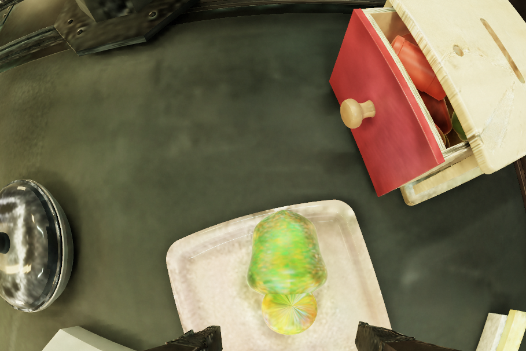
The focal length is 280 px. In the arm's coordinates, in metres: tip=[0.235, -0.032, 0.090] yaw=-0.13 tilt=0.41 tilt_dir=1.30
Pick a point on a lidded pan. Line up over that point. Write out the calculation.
Lidded pan: at (14, 275)
Spot straight below the gripper: (284, 317)
Error right in the picture ≈ -0.216 m
Error up in the picture ≈ -0.007 m (as if seen from straight overhead; perspective puts the point's pixel above the landing spot)
Picture right, in the arm's axes = (cos(yaw), sin(yaw)) = (cos(-0.13), sin(-0.13)) = (0.992, -0.130)
Picture up, in the arm's axes = (-sin(yaw), cos(yaw)) = (0.130, 0.992)
Move = error right * picture right + error up * picture up = -0.216 * (0.992, -0.130) + (-0.007) * (0.130, 0.992) = (-0.215, 0.021) m
Goal = tip + move = (0.235, -0.032) + (-0.215, 0.021) = (0.020, -0.011) m
Distance to move = sqrt((-0.215)^2 + 0.021^2) = 0.216 m
Lined up before the move (within 0.02 m)? 0.216 >= 0.02, so no
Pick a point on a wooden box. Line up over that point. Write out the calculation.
Wooden box: at (449, 28)
Spot straight below the gripper: (284, 317)
Error right in the picture ≈ 0.107 m
Error up in the picture ≈ 0.168 m
Picture right, in the arm's axes = (cos(yaw), sin(yaw)) = (cos(-0.13), sin(-0.13)) = (0.992, -0.130)
Picture up, in the arm's axes = (-sin(yaw), cos(yaw)) = (0.130, 0.992)
Move = error right * picture right + error up * picture up = 0.107 * (0.992, -0.130) + 0.168 * (0.130, 0.992) = (0.128, 0.153) m
Goal = tip + move = (0.235, -0.032) + (0.128, 0.153) = (0.363, 0.121) m
Distance to move = sqrt(0.128^2 + 0.153^2) = 0.199 m
Lined up before the move (within 0.02 m)? 0.199 >= 0.02, so no
